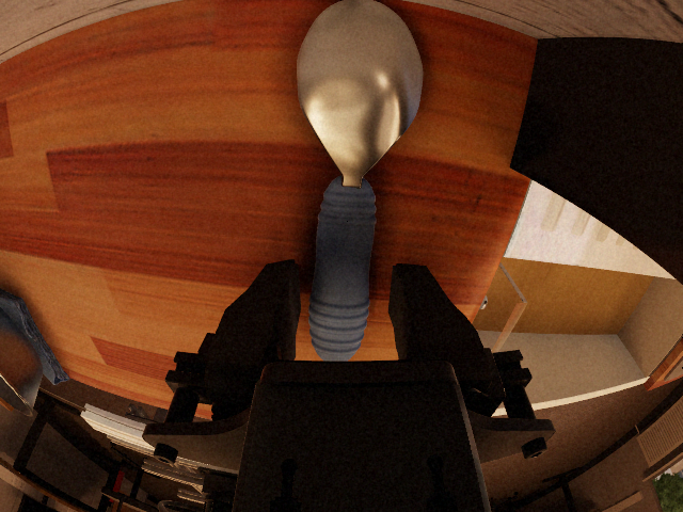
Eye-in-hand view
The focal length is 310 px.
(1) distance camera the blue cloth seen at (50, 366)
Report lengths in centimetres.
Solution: About 16.0 cm.
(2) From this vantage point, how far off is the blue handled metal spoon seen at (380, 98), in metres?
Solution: The blue handled metal spoon seen at (380, 98) sits about 0.068 m away.
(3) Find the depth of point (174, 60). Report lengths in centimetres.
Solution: It's roughly 7.4 cm from the lens.
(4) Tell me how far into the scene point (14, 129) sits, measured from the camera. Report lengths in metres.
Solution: Estimated at 0.076 m.
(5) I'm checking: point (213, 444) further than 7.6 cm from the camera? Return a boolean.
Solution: false
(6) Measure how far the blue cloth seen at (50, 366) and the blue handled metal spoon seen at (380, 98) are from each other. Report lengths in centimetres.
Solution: Just about 29.1 cm.
